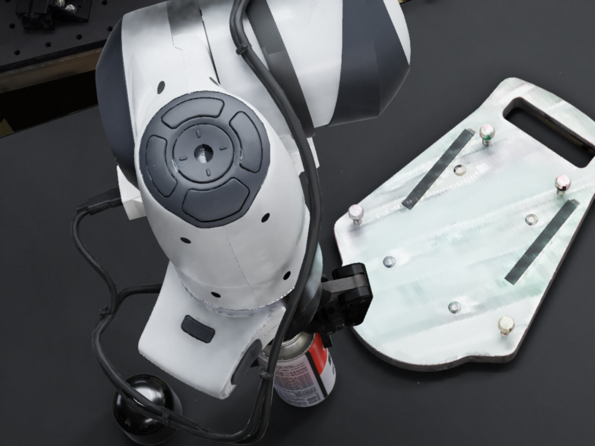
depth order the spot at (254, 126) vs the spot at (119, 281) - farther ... spot at (119, 281)
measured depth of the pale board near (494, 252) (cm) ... 112.3
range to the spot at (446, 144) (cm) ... 116.5
